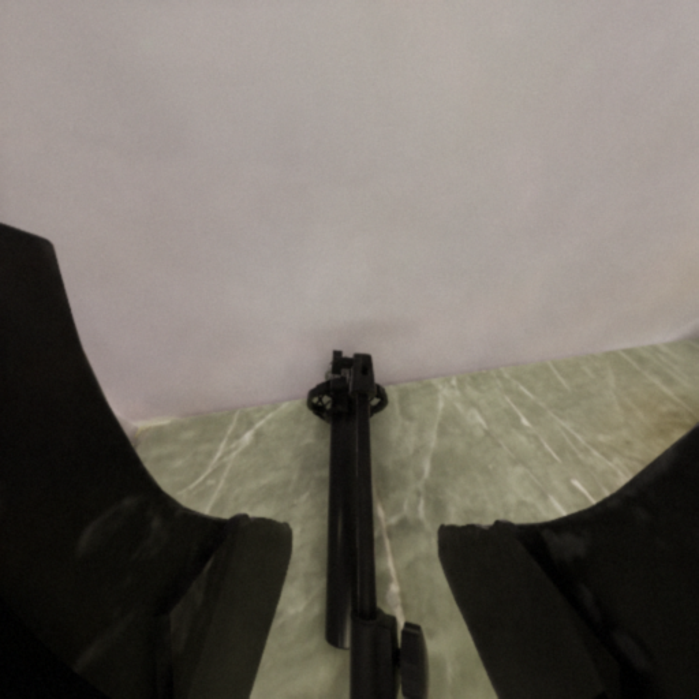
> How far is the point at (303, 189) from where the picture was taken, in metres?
0.158 m
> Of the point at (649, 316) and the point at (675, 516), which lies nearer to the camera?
The point at (675, 516)
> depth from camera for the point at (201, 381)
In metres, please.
0.265 m
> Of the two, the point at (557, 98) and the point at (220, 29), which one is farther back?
The point at (557, 98)
